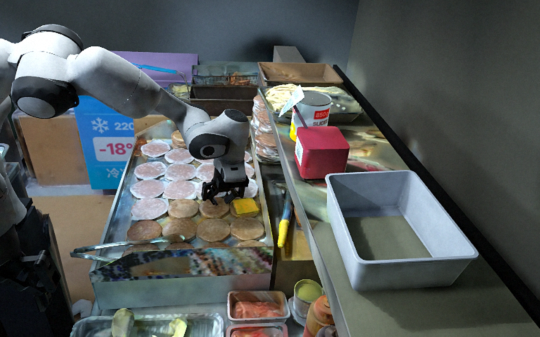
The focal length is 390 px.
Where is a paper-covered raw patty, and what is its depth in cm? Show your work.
Pixel: (182, 174)
Edges: (165, 172), (197, 172)
Apparent span = 197 - 165 = 32 px
Real span ≈ 11.2 cm
Distance from the camera = focal length · real span / apparent span = 390 · 11.2 / 32 = 136.5 cm
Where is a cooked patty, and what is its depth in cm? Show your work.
Pixel: (221, 212)
Edges: (199, 208), (229, 208)
Apparent span = 229 - 199 = 30 px
Real span ≈ 9.7 cm
Distance from the camera = focal length · real span / apparent span = 390 · 9.7 / 30 = 126.1 cm
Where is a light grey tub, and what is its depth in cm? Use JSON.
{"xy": [353, 199], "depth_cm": 80.5}
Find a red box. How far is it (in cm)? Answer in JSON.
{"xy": [313, 159], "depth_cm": 85.8}
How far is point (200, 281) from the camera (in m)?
1.05
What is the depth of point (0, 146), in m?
1.55
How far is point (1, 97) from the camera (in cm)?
83.8
